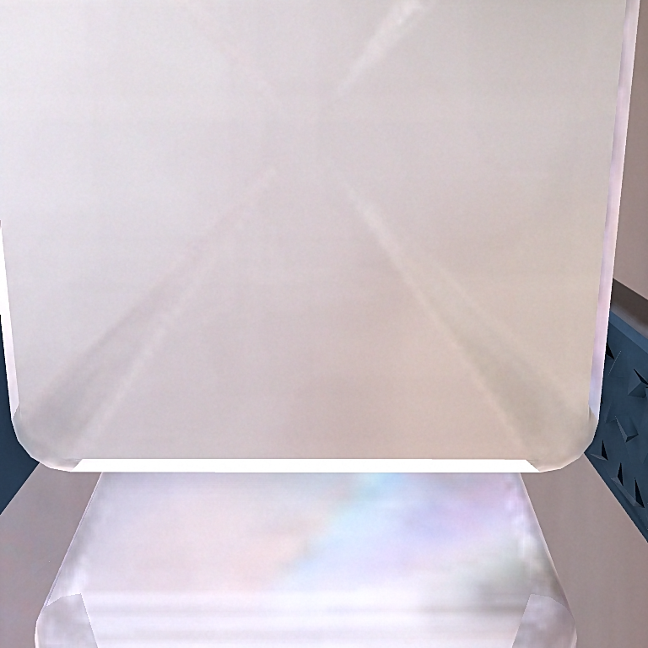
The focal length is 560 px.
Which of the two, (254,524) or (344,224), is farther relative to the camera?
(254,524)

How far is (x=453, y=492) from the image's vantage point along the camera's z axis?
71 mm

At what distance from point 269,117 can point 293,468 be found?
30 millimetres

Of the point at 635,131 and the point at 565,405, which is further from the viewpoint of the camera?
the point at 635,131

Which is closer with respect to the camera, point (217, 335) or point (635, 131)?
point (217, 335)

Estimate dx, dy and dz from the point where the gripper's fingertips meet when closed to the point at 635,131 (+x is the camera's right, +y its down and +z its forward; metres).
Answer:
(0.131, -0.078, 0.137)

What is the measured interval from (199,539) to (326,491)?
1.7 centimetres

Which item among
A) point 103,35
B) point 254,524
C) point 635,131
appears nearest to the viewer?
point 103,35

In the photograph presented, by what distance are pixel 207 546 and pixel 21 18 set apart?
0.171 ft

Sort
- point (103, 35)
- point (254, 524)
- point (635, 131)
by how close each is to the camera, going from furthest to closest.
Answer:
1. point (635, 131)
2. point (254, 524)
3. point (103, 35)

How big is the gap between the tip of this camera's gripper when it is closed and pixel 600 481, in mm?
181

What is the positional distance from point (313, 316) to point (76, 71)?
0.086ft

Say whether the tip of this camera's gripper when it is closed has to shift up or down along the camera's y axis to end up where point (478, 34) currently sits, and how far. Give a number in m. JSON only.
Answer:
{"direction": "up", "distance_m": 0.020}

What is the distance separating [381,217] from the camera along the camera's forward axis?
4.4 cm

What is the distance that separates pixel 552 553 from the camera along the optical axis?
22.5 cm

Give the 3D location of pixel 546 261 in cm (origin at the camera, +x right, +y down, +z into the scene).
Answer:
(1.8, -0.5, 4.5)

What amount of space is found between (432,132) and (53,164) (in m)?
0.030

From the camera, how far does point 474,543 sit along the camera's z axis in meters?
0.062

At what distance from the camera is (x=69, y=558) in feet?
0.200

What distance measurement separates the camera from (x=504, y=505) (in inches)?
2.69

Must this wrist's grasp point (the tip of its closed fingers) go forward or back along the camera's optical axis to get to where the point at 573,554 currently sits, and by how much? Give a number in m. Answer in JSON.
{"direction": "forward", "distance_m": 0.129}

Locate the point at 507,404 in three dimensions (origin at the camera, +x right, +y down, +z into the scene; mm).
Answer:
(16, 7, 47)

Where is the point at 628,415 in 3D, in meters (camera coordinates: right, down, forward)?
(0.034, 0.010, 0.062)

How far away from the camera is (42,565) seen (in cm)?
24.8

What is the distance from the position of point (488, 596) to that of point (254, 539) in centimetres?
2.5

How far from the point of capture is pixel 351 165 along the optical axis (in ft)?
0.144

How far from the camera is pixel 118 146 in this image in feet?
0.142
